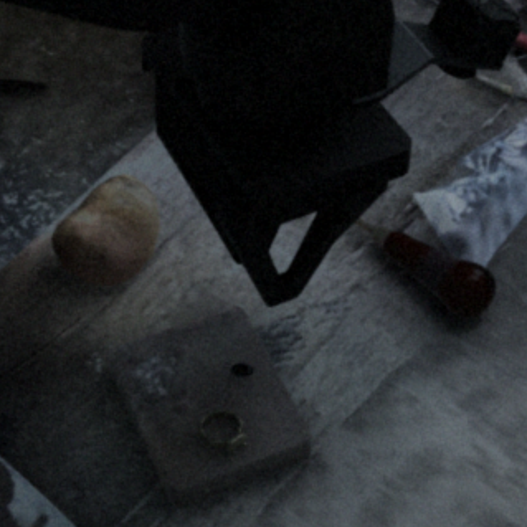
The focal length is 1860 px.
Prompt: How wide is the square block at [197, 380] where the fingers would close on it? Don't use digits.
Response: six centimetres

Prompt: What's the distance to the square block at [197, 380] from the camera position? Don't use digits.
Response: seventy-six centimetres

